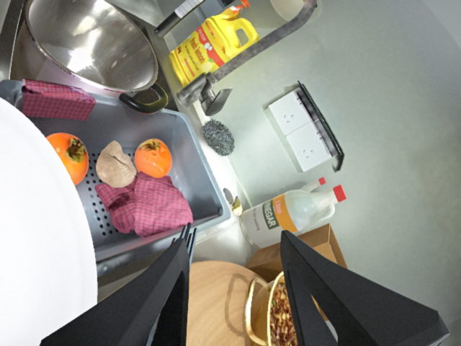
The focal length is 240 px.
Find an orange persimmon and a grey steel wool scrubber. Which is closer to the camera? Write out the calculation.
Orange persimmon: pixel (146, 159), depth ≈ 40.1 cm
Grey steel wool scrubber: pixel (221, 147), depth ≈ 50.0 cm
Compare the depths: 40.1 < 50.0
Answer: orange persimmon
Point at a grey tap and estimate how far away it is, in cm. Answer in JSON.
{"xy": [305, 13], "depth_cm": 36.7}
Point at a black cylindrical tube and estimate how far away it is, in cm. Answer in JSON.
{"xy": [168, 24], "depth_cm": 52.6}
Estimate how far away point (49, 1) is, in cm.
26.7
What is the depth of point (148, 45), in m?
0.449
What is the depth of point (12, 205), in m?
0.142
